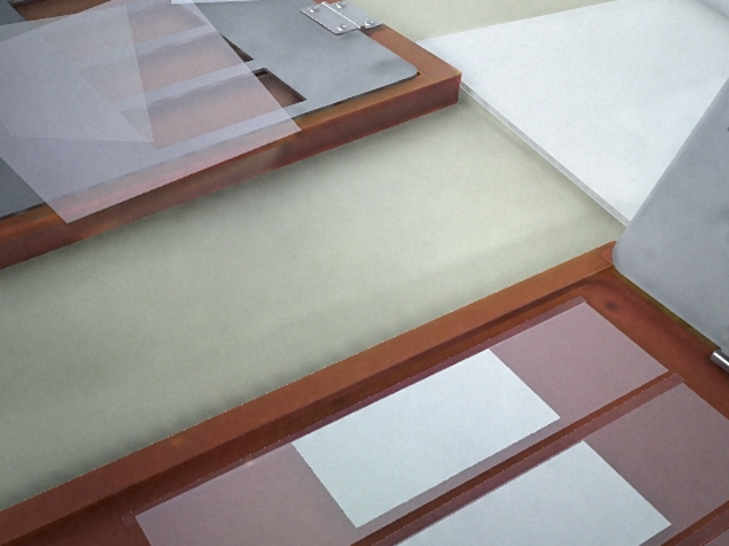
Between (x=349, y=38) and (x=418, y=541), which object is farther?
(x=349, y=38)

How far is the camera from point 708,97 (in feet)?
1.57

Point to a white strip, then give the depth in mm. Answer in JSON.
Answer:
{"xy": [413, 443], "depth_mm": 286}

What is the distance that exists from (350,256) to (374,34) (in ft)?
0.54

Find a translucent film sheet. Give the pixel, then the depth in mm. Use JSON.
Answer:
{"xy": [48, 103], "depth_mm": 420}

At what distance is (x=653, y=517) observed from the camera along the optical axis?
26.9 centimetres

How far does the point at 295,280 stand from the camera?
0.37 m

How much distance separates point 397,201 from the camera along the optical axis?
0.41 m

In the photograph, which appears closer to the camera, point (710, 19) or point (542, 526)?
point (542, 526)

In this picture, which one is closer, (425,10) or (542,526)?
(542,526)

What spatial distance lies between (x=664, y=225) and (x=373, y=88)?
0.17 meters

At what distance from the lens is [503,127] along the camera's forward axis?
45.8 cm

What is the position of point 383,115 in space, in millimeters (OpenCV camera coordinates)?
(9, -74, 445)

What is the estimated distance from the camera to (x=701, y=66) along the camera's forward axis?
0.50 meters

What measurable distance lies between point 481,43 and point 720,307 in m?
0.25

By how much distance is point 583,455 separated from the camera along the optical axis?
0.935 feet

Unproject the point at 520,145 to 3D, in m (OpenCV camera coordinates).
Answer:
(0.073, -0.060, 0.446)

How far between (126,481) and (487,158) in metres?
0.23

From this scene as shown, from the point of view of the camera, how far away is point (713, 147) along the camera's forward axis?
326 mm
